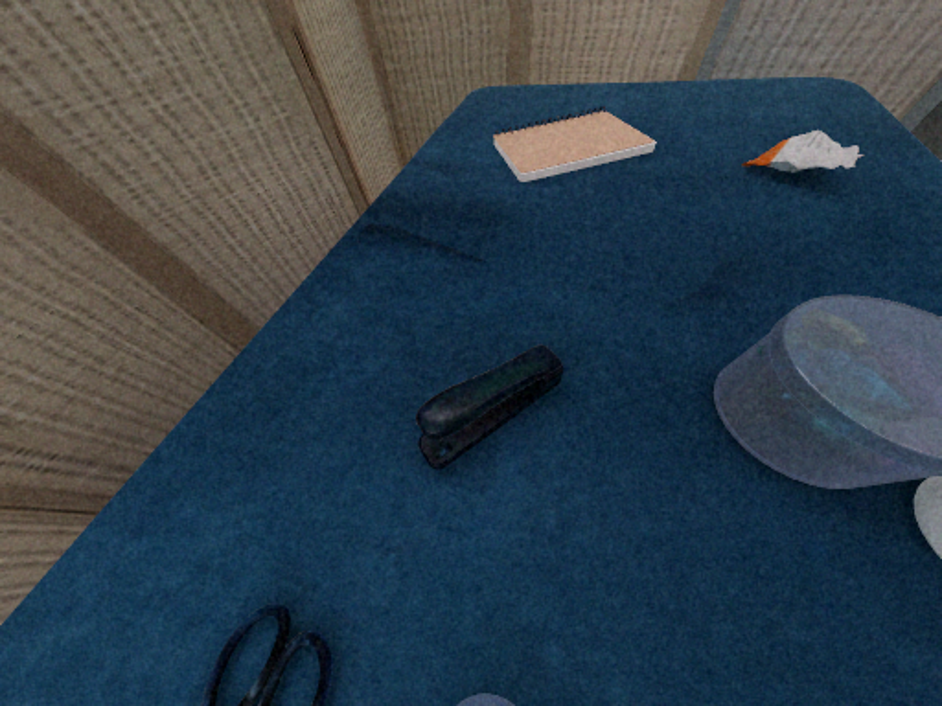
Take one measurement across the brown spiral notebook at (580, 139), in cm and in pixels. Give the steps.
True size ~ 21.1 cm
Edges: (502, 158), (632, 127)
Size in the image = sqrt((632 - 502)**2 + (158 - 127)**2) = 134 px
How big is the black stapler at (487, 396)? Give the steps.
True size ~ 12.1 cm
Edges: (418, 446), (551, 351)
Size in the image = sqrt((551 - 418)**2 + (446 - 351)**2) = 163 px
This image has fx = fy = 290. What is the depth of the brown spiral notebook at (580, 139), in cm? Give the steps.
Distance = focal length * true size / size in the image = 290 * 21.1 / 134 = 45.7 cm
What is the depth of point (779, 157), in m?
0.349
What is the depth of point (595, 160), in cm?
41.5
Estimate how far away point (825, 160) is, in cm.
32.2
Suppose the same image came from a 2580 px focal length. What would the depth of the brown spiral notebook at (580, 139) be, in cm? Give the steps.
Distance = focal length * true size / size in the image = 2580 * 21.1 / 134 = 406.3 cm
